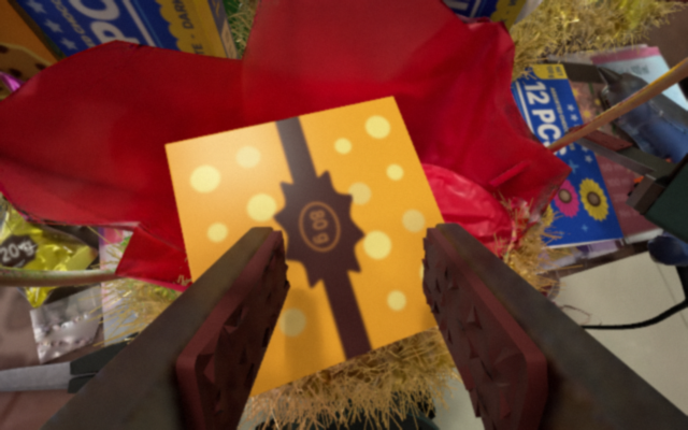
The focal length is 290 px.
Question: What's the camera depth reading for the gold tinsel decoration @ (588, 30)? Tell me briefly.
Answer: About 295mm from the camera.

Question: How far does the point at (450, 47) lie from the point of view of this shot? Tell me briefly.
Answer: 196mm from the camera.

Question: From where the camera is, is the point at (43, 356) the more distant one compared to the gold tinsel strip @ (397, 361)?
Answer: yes

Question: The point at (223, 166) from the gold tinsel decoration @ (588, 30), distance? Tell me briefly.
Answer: 390mm

